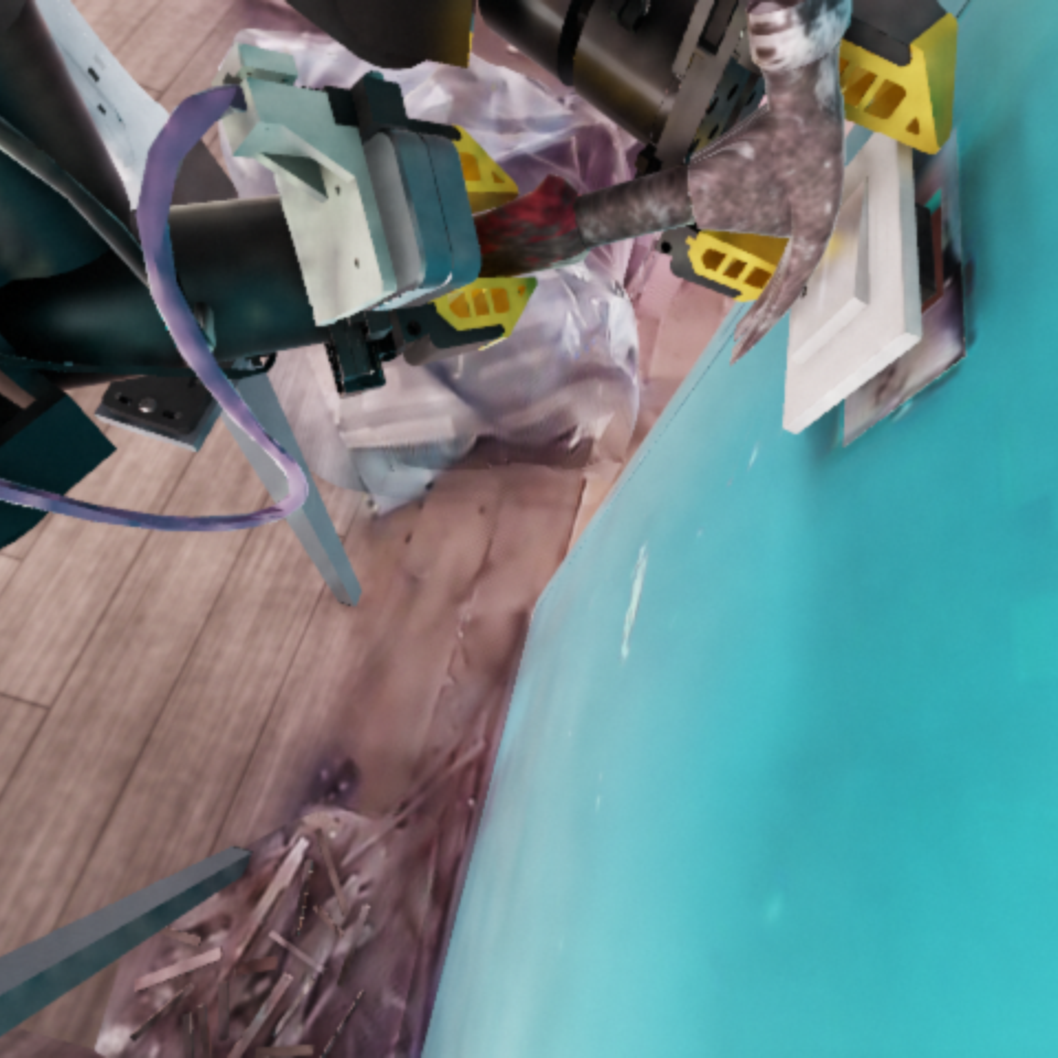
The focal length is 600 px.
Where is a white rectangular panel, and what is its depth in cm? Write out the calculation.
Position in the image: (878, 212)
Edge pixels: (820, 416), (912, 175)
Apparent span = √((912 − 820)² + (416 − 175)²) = 258 px
Real span ≈ 8.9 cm
Depth = focal length × real span / apparent span = 600 × 8.9 / 258 = 20.7 cm
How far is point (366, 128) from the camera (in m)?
0.164
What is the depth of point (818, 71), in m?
0.185
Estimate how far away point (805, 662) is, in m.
0.228
